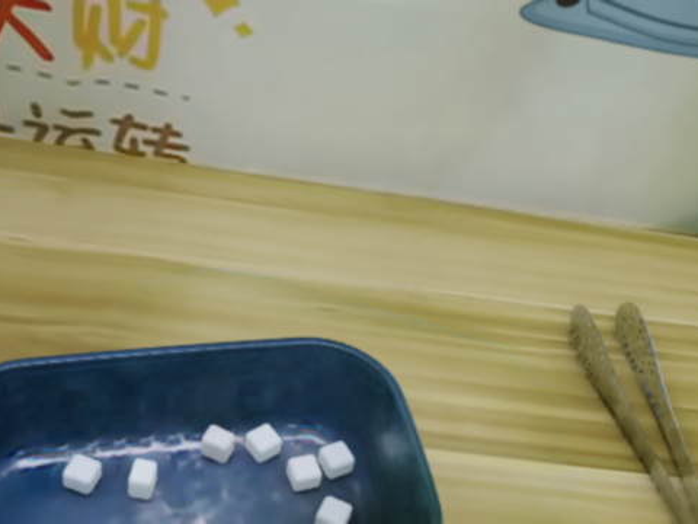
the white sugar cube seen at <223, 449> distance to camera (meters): 0.590
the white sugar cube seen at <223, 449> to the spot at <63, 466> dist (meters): 0.087
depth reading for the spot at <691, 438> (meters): 0.673
